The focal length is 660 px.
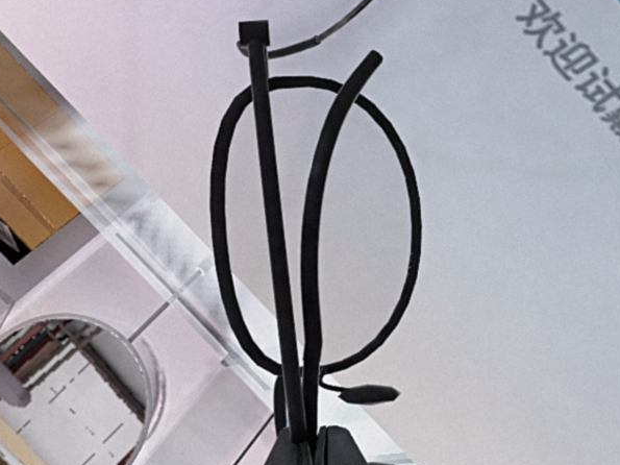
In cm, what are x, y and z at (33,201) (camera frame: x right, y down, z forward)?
(-79.2, -8.9, 185.4)

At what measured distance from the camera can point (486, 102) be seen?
182 millimetres

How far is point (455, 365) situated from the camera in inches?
10.52

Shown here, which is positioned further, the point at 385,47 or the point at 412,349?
the point at 412,349

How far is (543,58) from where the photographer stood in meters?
0.165

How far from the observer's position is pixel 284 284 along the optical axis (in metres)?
0.089

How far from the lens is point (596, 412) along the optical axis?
0.237 meters

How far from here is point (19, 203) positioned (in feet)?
6.007

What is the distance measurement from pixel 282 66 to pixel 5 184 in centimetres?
183.7

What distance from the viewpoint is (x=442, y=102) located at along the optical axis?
0.190 metres

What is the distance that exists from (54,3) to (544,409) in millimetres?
254

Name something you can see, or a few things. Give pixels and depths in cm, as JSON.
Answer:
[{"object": "spectacles", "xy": [319, 222], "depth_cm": 9.5}]

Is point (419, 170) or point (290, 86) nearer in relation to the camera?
point (290, 86)

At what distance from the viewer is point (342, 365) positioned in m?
0.115

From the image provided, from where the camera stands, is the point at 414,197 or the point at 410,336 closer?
the point at 414,197

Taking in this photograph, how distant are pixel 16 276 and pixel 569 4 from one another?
184.1cm

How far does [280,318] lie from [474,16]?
0.371 feet

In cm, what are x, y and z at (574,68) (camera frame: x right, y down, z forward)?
(6.4, -4.0, 16.2)
